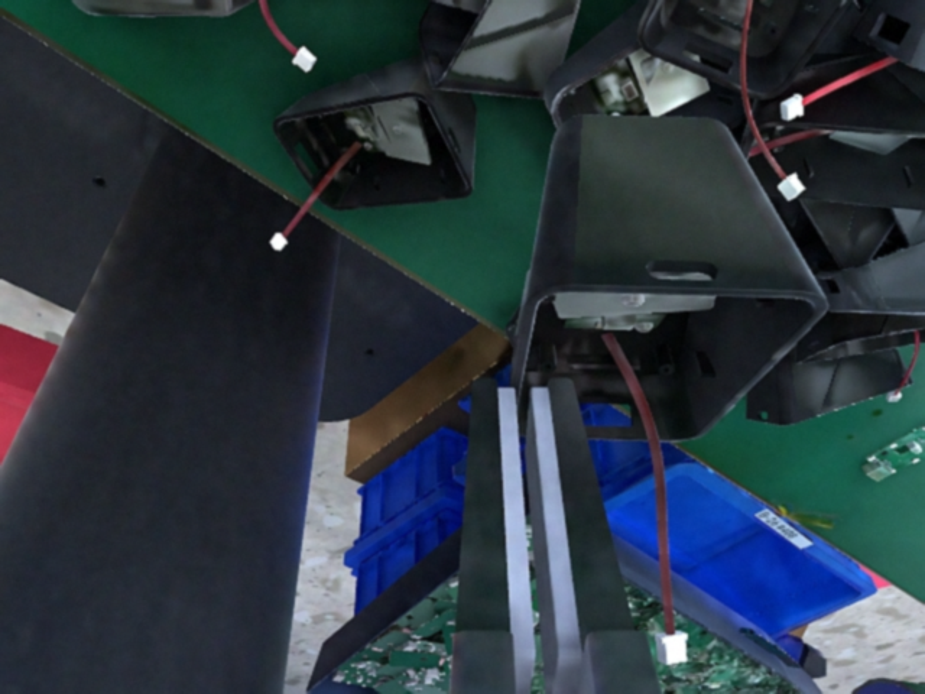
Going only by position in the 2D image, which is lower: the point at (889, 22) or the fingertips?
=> The fingertips.
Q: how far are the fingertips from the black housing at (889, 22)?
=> Roughly 166 mm.
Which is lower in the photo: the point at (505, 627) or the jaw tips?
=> The point at (505, 627).
